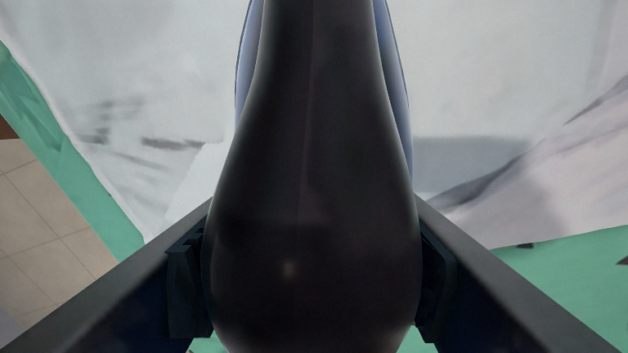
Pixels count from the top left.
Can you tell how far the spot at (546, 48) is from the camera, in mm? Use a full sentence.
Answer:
Measured from the camera, the spot at (546, 48) is 147 millimeters away.
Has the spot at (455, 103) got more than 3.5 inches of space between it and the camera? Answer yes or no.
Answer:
Yes
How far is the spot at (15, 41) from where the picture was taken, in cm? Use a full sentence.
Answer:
The distance between the lens and the spot at (15, 41) is 15.7 centimeters.
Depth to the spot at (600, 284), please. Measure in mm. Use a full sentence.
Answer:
The distance between the lens and the spot at (600, 284) is 219 millimeters.
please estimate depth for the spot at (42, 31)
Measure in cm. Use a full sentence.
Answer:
The distance between the lens and the spot at (42, 31) is 15.5 centimeters.
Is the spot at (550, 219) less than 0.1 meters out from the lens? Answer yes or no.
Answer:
No
